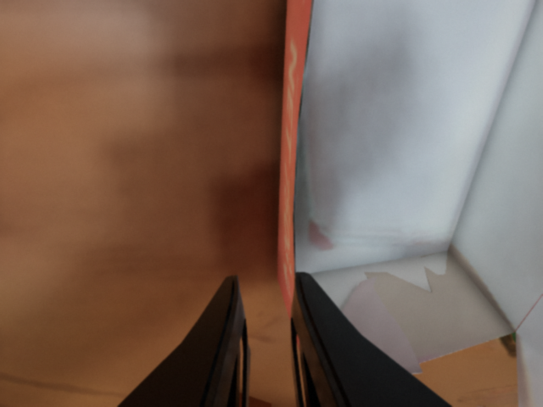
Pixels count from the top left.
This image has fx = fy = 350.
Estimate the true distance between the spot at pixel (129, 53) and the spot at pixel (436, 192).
0.164 meters.
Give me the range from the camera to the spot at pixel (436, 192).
0.193 meters.
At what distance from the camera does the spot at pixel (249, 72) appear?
0.142 meters.
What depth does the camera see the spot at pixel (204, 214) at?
0.169 meters.
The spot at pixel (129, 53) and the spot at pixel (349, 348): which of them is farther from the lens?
The spot at pixel (129, 53).
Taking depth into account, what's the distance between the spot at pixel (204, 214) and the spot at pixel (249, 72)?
0.069 meters.
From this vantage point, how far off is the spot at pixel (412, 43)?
0.145 meters.
